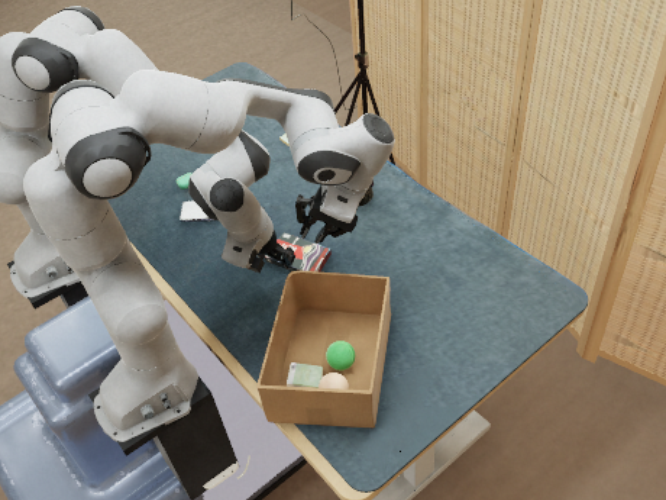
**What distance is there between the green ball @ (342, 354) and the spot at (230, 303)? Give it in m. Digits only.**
0.3

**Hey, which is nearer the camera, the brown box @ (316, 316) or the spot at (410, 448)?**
spot at (410, 448)

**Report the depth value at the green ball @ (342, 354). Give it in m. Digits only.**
1.5

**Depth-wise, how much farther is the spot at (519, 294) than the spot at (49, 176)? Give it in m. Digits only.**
0.6

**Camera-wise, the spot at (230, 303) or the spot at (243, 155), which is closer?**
spot at (243, 155)

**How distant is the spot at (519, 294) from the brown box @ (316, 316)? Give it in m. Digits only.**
0.5

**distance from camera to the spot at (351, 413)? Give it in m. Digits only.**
1.4

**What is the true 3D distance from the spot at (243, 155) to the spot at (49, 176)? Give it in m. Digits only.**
0.5

